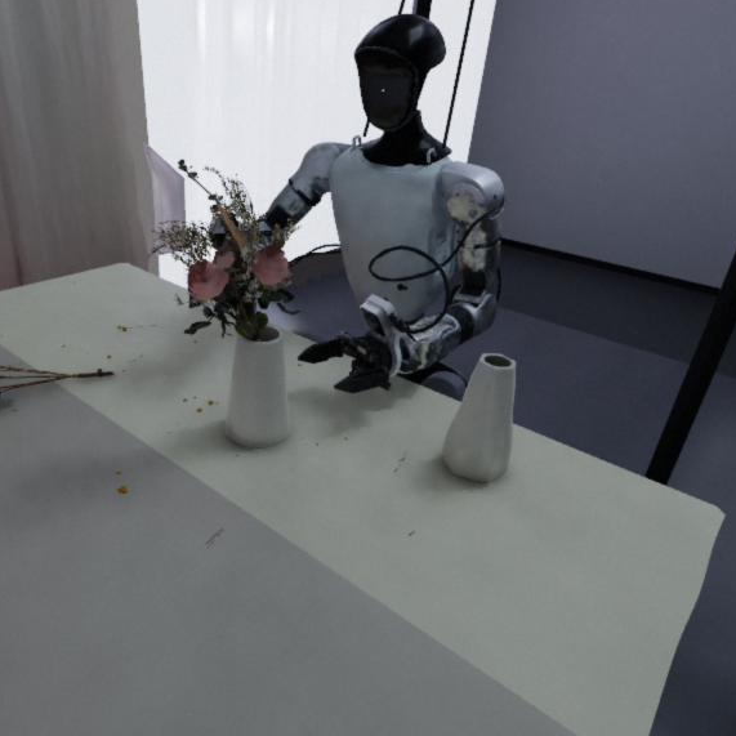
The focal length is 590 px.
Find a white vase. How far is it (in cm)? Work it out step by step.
Pixel: (491, 437)
Endpoints: (469, 479), (501, 354)
Size in the image = sqrt((501 - 469)^2 + (479 - 354)^2) = 129 px
Actual size ≈ 15.2 cm
Distance from the camera = focal length * actual size / size in the image = 590 * 15.2 / 129 = 69.5 cm
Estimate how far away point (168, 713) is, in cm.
43.1
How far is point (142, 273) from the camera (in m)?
1.279
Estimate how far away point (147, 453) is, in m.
0.709
